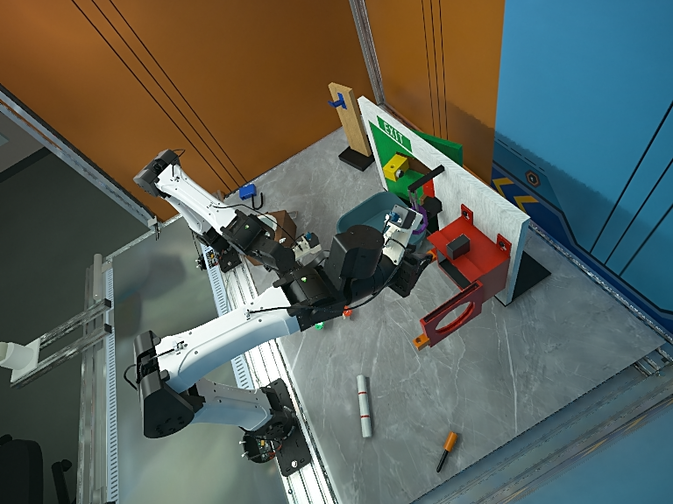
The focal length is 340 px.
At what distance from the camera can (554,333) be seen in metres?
0.725

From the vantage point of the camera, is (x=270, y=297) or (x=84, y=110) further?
(x=84, y=110)

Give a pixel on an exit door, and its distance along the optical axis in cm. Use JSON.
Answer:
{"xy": [423, 157], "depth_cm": 69.8}

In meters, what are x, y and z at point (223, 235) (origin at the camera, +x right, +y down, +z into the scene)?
(-0.264, -0.038, 0.808)

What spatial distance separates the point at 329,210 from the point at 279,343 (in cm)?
44.8

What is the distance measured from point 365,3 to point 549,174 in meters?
0.798

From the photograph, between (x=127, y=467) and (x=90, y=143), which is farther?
(x=90, y=143)

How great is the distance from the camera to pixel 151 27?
0.936m

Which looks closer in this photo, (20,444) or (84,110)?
(84,110)

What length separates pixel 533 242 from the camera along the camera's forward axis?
84.5 centimetres

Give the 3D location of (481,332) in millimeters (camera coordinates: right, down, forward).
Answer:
(325, 180, 772)

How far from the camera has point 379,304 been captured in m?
0.885

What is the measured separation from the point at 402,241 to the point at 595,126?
0.395m

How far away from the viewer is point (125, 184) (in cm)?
119.8

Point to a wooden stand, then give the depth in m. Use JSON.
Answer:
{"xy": [344, 99], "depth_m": 1.009}

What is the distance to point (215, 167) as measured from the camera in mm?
1297

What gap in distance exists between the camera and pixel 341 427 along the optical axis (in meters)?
0.757

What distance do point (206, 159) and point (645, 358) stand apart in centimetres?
134.8

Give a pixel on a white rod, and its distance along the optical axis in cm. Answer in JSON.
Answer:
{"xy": [365, 434], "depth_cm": 71.8}

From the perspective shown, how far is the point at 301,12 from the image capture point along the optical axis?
1.060 meters
